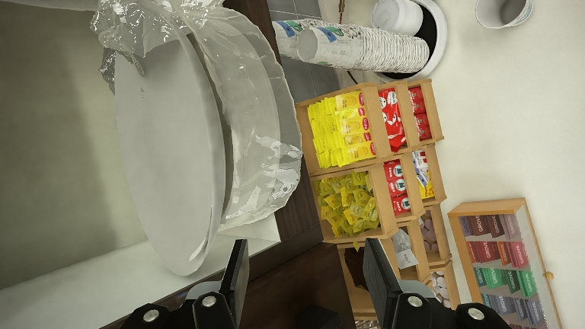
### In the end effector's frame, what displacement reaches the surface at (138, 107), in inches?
7.3 inches to the left, then 1.4 inches up, then 8.6 inches forward

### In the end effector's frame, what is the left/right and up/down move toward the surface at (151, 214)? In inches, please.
6.7 inches to the left, then 3.2 inches down

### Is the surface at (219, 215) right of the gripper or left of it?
left

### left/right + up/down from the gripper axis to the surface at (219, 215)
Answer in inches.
2.3 inches to the left, then 0.5 inches down

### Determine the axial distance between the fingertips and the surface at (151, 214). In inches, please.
6.9 inches

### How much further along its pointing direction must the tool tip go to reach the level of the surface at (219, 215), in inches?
2.2 inches

